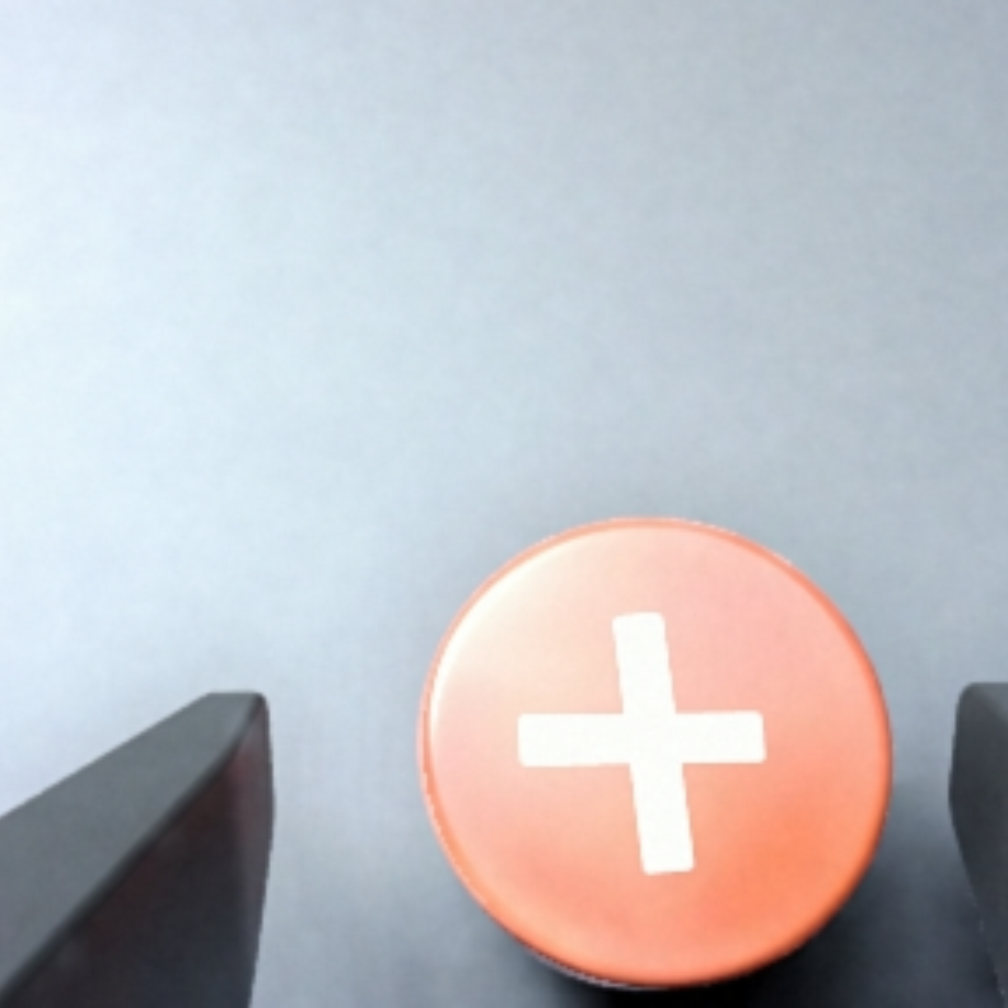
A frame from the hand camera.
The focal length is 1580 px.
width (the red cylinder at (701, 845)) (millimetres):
28
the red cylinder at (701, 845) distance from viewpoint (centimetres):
9.3
